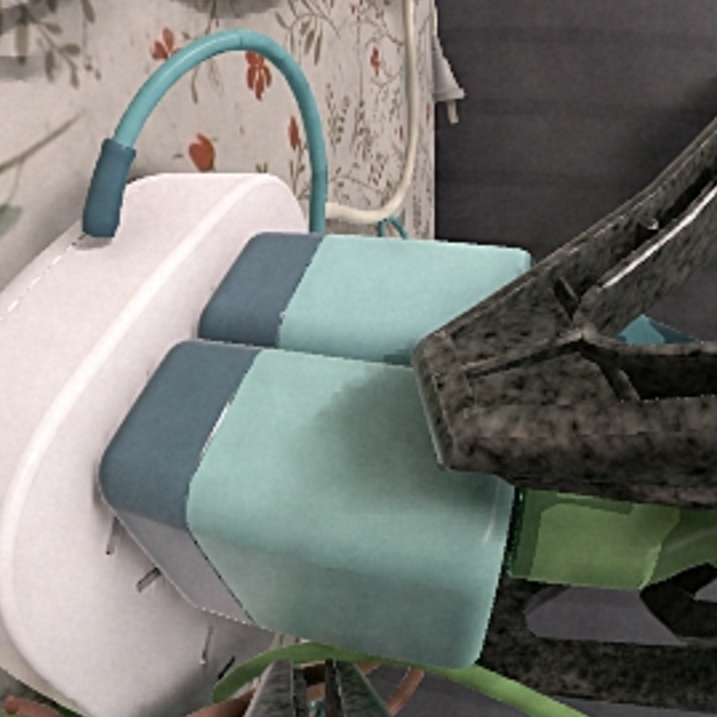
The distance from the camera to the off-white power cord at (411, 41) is 30.6 centimeters.
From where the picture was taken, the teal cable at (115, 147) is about 7.7 centimeters away.
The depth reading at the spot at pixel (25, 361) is 6.7 centimeters.
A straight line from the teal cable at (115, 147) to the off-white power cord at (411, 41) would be 27.8 centimeters long.
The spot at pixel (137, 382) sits 7.4 centimeters from the camera.
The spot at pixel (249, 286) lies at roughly 8.6 centimeters from the camera.
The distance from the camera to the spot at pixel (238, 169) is 15.5 centimeters.
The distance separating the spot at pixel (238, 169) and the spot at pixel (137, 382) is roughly 9.7 centimeters.
